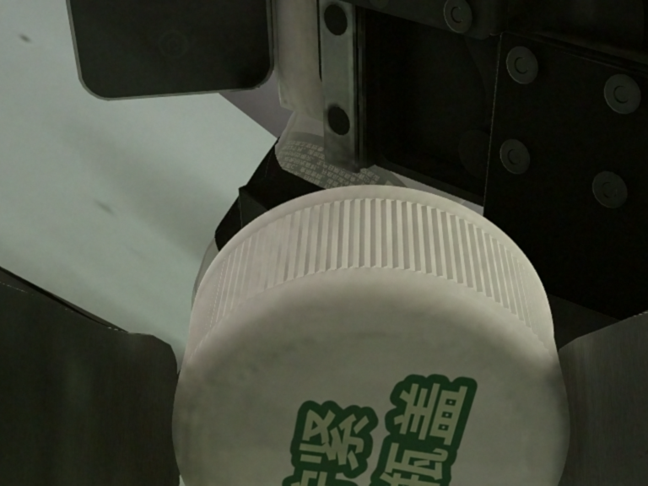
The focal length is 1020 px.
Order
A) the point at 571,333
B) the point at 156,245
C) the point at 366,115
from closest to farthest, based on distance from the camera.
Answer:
the point at 571,333 → the point at 366,115 → the point at 156,245

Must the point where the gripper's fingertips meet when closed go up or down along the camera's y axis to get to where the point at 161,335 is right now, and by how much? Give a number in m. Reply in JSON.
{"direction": "down", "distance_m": 0.030}

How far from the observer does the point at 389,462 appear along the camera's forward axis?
0.074 meters

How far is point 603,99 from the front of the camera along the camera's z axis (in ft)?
0.477

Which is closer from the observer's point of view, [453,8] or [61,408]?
[61,408]

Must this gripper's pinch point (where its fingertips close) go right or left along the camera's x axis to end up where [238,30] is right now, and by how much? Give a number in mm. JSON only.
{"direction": "left", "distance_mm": 21}

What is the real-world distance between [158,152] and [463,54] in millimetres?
355

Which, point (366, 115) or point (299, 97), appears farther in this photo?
point (299, 97)

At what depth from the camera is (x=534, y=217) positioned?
0.161m

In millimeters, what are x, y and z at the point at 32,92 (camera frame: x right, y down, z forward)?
(-142, -74, 504)

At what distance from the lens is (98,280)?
41.6cm

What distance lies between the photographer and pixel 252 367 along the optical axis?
0.229 feet

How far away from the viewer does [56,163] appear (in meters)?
0.467

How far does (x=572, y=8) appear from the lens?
0.160 m

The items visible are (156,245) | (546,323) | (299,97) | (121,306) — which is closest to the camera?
(546,323)

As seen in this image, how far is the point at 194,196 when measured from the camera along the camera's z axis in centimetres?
50.8

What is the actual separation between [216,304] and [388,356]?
14 millimetres

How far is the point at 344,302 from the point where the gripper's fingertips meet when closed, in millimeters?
14

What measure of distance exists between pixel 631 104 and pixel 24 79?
42.0 cm

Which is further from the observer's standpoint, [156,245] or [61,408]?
[156,245]

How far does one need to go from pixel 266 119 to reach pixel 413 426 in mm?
618

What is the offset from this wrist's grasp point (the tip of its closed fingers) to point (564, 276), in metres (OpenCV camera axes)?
(0.035, -0.001, 0.080)

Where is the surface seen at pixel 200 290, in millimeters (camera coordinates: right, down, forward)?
(-10, 4, 82)

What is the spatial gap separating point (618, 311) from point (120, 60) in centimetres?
11.6

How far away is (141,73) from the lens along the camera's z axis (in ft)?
0.707

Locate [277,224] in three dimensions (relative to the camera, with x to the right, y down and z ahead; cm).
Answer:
(-0.4, -0.1, 7.7)
